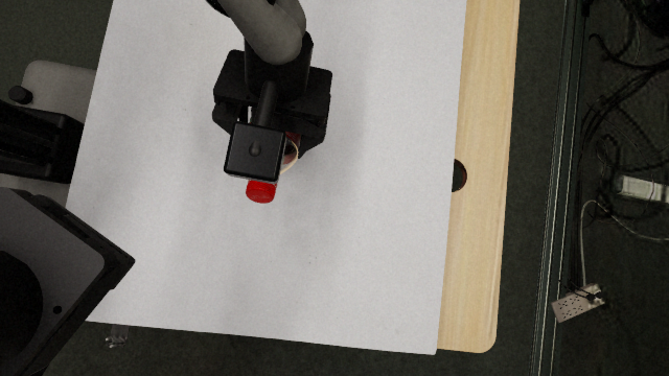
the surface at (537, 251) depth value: 122 cm.
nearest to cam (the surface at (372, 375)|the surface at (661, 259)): The surface at (372, 375).
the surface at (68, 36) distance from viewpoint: 112 cm.
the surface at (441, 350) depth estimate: 114 cm.
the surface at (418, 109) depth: 51 cm.
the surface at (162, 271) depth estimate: 44 cm.
